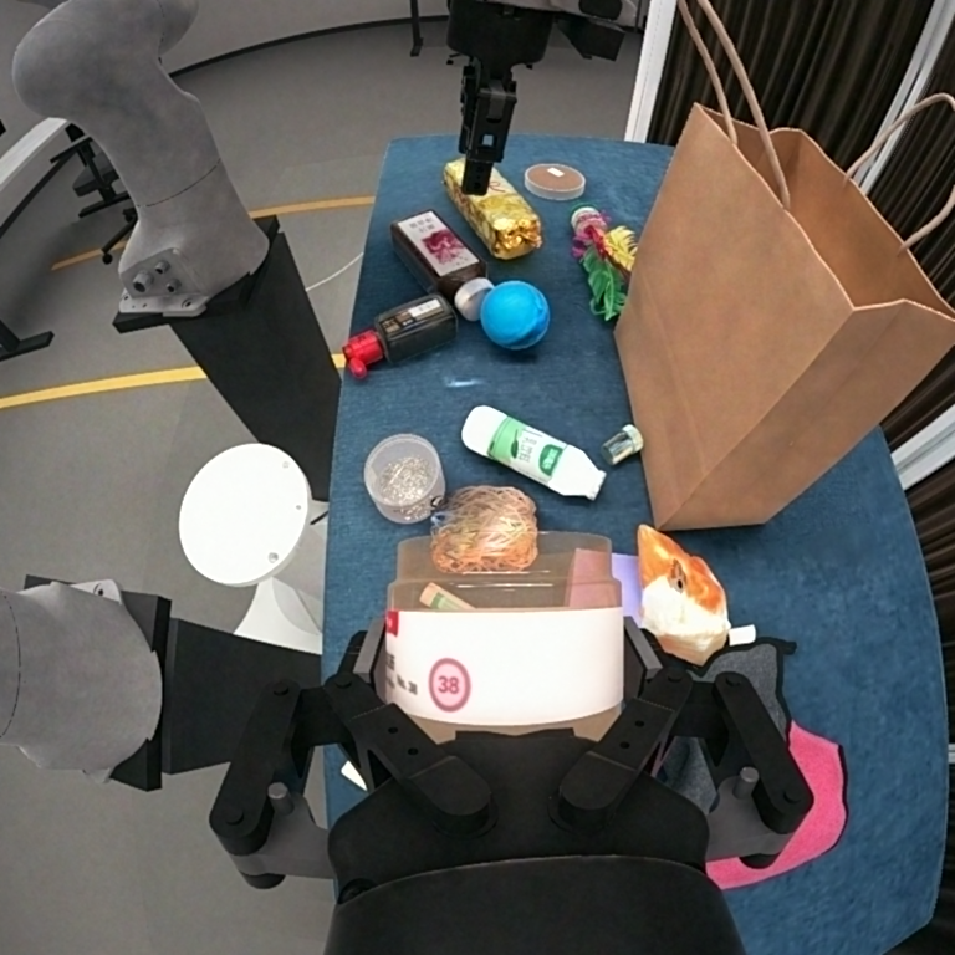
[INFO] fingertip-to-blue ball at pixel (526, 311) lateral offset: 3.3 cm to the right.
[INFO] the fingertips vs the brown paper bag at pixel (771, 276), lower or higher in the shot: Lower.
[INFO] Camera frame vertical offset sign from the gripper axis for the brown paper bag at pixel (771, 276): Up.
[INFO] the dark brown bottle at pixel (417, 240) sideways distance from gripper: 7.4 cm to the left.
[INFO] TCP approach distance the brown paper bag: 4.7 cm.
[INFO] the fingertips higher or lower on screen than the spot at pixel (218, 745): Higher.
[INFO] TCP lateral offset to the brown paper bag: 13.5 cm to the right.
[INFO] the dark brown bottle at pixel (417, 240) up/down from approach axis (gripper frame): 23.8 cm up.
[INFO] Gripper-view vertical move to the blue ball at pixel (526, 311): Up.
